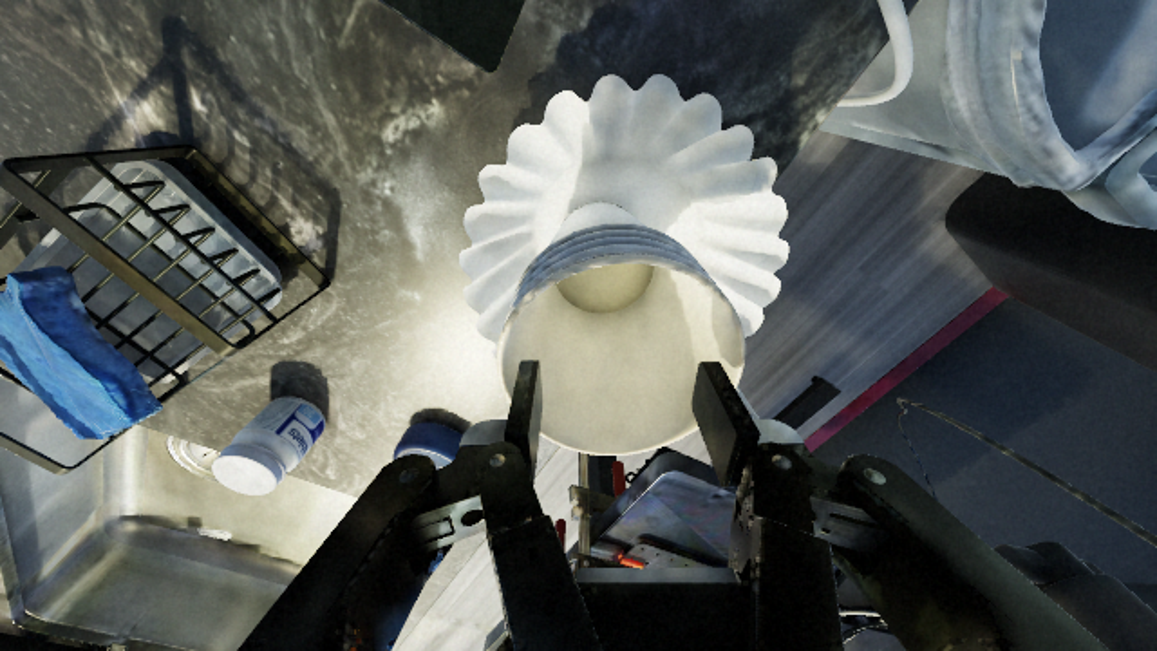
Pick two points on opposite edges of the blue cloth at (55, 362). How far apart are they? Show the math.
True size ≈ 6.0 cm
Edges: (23, 384), (99, 332)
Size in the image = √((99 - 23)² + (384 - 332)²) = 92 px
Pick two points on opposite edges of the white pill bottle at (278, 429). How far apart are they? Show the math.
True size ≈ 4.9 cm
Edges: (258, 413), (307, 452)
Size in the image = √((307 - 258)² + (452 - 413)²) = 63 px
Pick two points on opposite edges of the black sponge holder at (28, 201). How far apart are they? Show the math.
True size ≈ 11.8 cm
Edges: (93, 296), (219, 170)
Size in the image = √((219 - 93)² + (296 - 170)²) = 178 px
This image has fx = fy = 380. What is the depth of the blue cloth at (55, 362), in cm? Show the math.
Distance = focal length × true size / size in the image = 380 × 6.0 / 92 = 24.8 cm
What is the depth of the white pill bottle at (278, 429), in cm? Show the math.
Distance = focal length × true size / size in the image = 380 × 4.9 / 63 = 29.6 cm
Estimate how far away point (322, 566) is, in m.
0.07
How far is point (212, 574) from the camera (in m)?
0.68
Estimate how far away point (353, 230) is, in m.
0.26
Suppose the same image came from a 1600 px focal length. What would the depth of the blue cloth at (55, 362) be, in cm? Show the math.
Distance = focal length × true size / size in the image = 1600 × 6.0 / 92 = 104.3 cm
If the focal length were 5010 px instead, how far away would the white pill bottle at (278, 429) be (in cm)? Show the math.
Distance = focal length × true size / size in the image = 5010 × 4.9 / 63 = 389.7 cm
